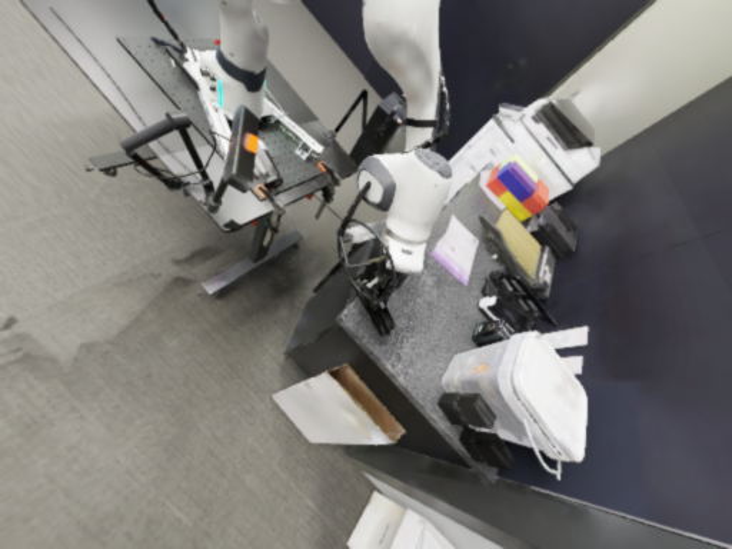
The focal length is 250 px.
### Please report the distance between the lens and the point at (401, 15).
A) 0.33 m
B) 0.12 m
C) 0.20 m
D) 0.07 m
A

### Tell me the distance between the open carton at (343, 405) and the point at (258, 155).
A) 0.38 m
B) 0.84 m
C) 0.26 m
D) 0.57 m
B

### Give the 3D distance separating the paper trimmer at (512, 252) and the point at (39, 210).
A) 3.07 m
B) 2.07 m
B

